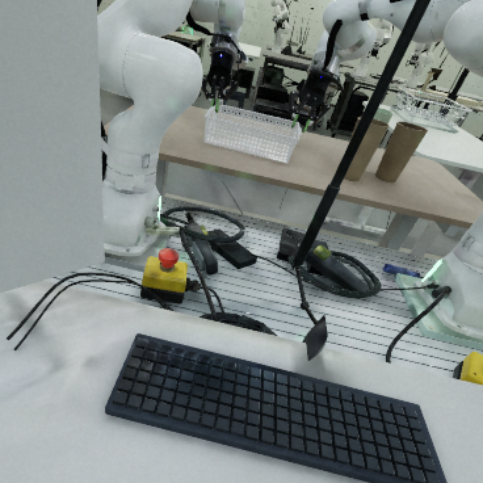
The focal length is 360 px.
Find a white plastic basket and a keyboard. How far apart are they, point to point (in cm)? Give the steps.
White plastic basket: pixel (263, 152), depth ≈ 108.1 cm
Keyboard: pixel (244, 416), depth ≈ 46.2 cm
Offset in the image plane ≈ 59.8 cm
Depth offset = 108.1 - 46.2 = 61.9 cm
Total distance = √(offset in the image plane² + depth offset²) = √(59.8² + 61.9²) = 86.1 cm
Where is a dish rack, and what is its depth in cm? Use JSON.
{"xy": [404, 114], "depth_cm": 228.5}
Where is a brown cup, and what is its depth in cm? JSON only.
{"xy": [403, 134], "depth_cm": 102.7}
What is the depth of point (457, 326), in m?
0.793
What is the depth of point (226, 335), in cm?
60.1
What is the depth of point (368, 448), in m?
0.457
